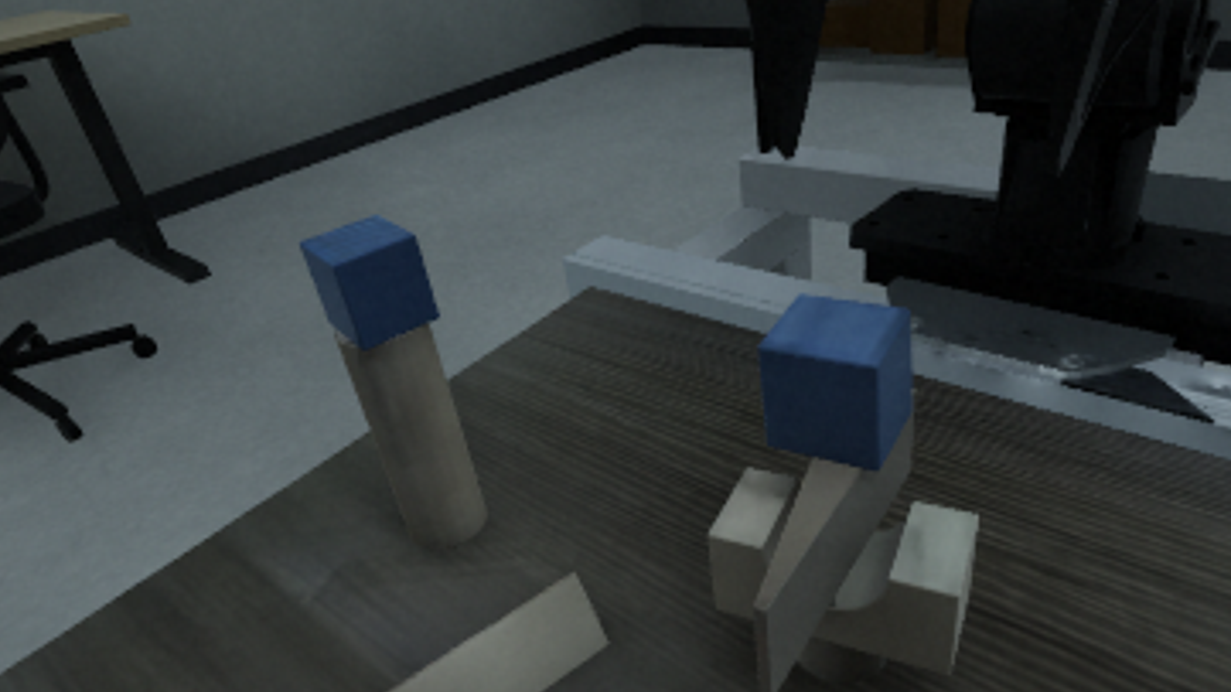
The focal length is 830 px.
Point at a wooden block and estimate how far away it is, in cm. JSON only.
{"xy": [881, 601], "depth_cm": 19.8}
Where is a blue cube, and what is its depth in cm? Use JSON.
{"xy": [847, 407], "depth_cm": 19.3}
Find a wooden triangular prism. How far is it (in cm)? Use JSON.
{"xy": [540, 656], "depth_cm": 25.0}
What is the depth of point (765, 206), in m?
0.664
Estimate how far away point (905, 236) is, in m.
0.433
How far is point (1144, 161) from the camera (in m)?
0.366
